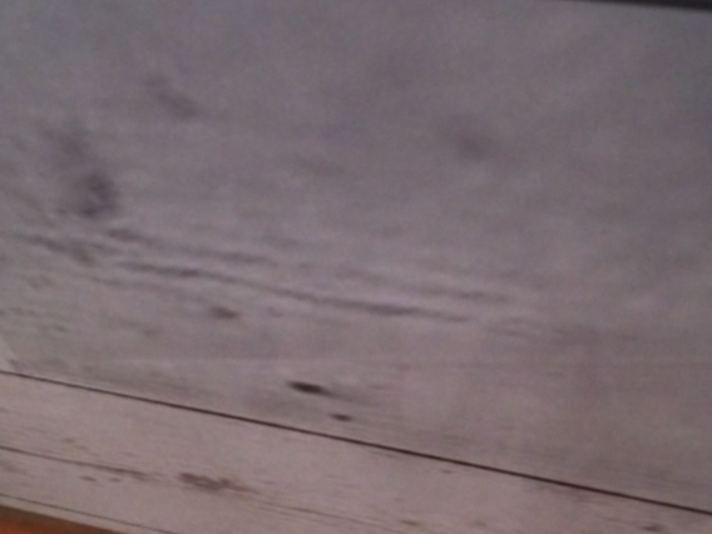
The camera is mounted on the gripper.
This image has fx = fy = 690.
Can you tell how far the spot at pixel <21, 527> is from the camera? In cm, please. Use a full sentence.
The spot at pixel <21, 527> appears at a camera distance of 25.7 cm.
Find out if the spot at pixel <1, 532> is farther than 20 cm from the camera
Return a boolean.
True
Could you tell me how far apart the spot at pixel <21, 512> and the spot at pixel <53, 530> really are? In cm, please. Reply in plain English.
Straight-line distance, the spot at pixel <21, 512> to the spot at pixel <53, 530>: 1.6 cm.
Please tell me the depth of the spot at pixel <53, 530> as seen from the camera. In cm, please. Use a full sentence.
Measured from the camera, the spot at pixel <53, 530> is 25.6 cm away.
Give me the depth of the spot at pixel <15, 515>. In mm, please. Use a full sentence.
The estimated depth of the spot at pixel <15, 515> from the camera is 259 mm.
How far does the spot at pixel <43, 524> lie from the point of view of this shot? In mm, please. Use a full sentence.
The spot at pixel <43, 524> sits 257 mm from the camera.
